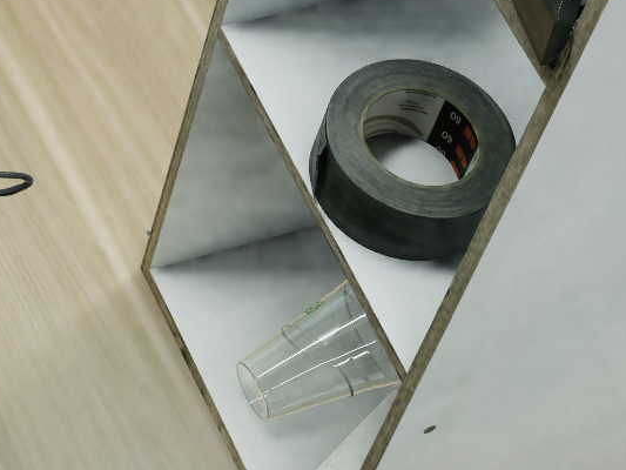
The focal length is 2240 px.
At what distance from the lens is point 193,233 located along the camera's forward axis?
173.1 centimetres

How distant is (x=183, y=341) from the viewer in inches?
67.65

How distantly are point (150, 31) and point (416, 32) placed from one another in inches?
16.46

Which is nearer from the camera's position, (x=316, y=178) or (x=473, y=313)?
(x=473, y=313)

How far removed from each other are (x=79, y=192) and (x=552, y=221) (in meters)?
0.622

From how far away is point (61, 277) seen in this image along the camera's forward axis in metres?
1.745

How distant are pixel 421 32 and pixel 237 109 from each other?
151mm

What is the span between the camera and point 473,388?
1.417 meters

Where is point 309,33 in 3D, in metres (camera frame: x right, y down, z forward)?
(-0.002, -0.137, 1.525)

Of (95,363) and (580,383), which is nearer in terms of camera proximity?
(580,383)

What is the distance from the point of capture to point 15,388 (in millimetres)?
1680

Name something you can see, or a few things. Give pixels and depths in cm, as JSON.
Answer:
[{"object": "black round tape roll", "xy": [426, 213], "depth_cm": 139.6}]

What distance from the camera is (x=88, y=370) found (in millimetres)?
1703

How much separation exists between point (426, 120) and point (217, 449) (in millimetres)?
351

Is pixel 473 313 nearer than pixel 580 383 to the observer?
Yes

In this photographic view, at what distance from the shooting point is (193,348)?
171.6 cm

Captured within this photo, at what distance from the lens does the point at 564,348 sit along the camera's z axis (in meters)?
1.428

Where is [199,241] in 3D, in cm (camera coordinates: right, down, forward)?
(-8.9, 0.5, 174.6)
